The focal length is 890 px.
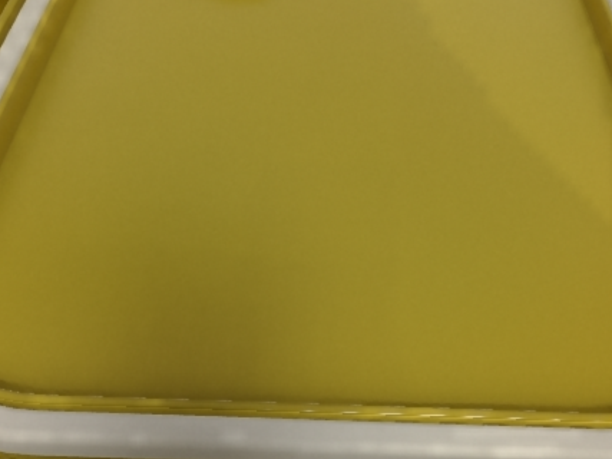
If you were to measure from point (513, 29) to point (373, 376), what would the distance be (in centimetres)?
10.7

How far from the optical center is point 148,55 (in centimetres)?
19.3

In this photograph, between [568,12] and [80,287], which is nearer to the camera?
[80,287]

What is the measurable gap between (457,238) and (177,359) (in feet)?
0.17

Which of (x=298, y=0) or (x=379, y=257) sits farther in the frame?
(x=298, y=0)

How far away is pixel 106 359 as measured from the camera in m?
0.13

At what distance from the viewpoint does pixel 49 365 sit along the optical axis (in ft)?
0.43

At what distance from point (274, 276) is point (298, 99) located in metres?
0.05

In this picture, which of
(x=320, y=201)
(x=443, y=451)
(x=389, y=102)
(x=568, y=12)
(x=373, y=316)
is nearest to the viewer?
(x=443, y=451)

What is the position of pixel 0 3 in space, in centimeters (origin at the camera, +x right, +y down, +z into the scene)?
(-6.8, -5.0, 20.2)

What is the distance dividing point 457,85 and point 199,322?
0.08 metres

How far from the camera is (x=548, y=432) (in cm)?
11.4

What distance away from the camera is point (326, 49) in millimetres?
196

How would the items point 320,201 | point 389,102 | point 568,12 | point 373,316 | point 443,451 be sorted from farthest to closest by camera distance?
point 568,12 → point 389,102 → point 320,201 → point 373,316 → point 443,451

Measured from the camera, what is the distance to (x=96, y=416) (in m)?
0.12

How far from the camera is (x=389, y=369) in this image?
0.13 metres

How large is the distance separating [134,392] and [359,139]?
70mm

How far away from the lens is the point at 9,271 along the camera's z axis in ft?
0.47

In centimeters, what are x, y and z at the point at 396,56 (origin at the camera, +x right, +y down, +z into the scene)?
(2.0, -3.7, 19.4)

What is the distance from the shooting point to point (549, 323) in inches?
5.39

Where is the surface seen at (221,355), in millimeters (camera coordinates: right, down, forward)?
(-13, 19, 132)
